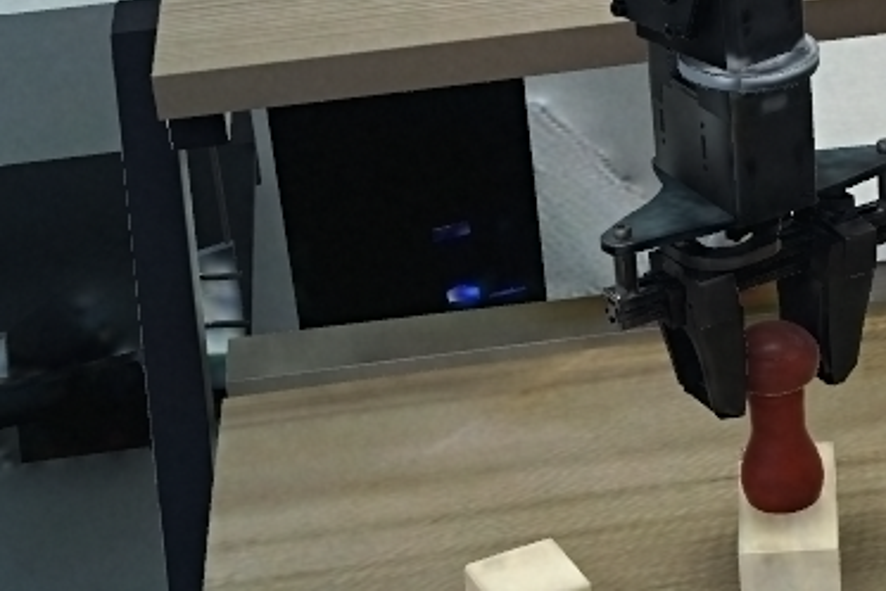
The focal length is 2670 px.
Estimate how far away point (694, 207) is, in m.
0.76
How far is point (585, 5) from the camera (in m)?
0.90
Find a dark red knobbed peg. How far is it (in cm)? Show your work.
Position in the image: (794, 466)
Edges: (782, 320), (782, 514)
Apparent size = 514 - 320 = 194 px
Real size ≈ 6.0 cm
Depth = focal length · real size / apparent size = 2670 · 6.0 / 194 = 82.6 cm
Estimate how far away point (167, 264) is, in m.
0.94
